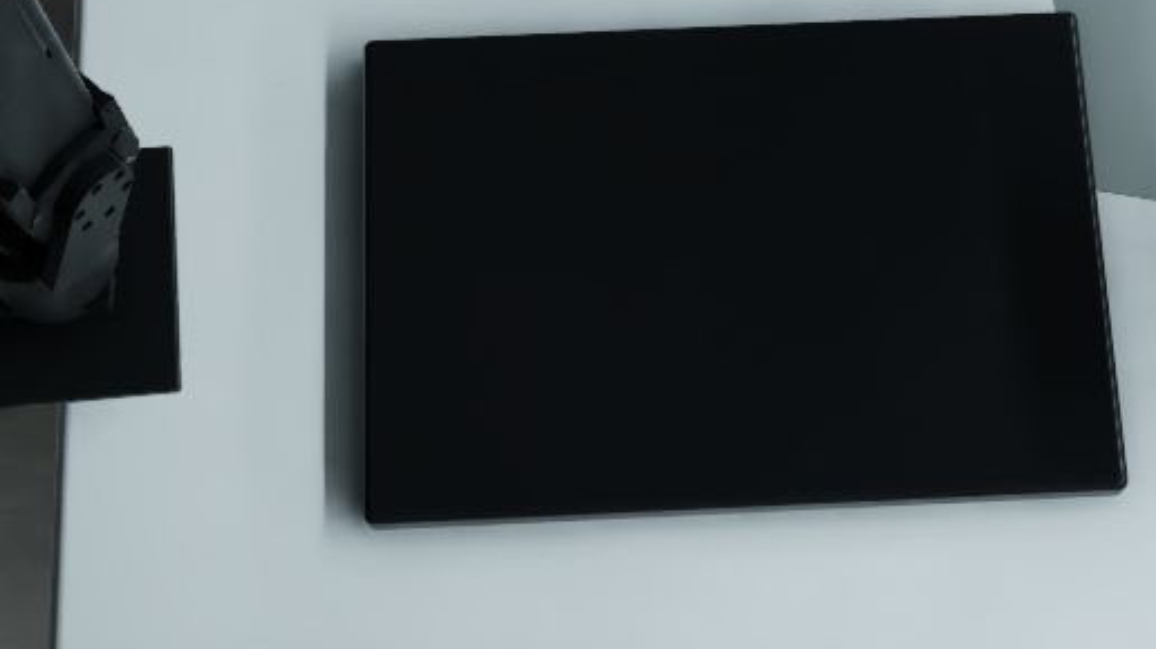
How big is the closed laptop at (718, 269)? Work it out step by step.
Physical size ≈ 37.8 cm
Edge pixels: (363, 286), (1101, 251)
Size in pixels = sqrt((1101 - 363)^2 + (286 - 251)^2) = 739 px
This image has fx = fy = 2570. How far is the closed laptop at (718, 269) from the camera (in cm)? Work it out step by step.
Depth = focal length * physical size / size in pixels = 2570 * 37.8 / 739 = 131.5 cm
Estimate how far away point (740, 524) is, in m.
1.288
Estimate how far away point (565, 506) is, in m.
1.268
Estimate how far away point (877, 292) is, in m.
1.310
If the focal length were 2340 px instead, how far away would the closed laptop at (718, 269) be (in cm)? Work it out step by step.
Depth = focal length * physical size / size in pixels = 2340 * 37.8 / 739 = 119.7 cm
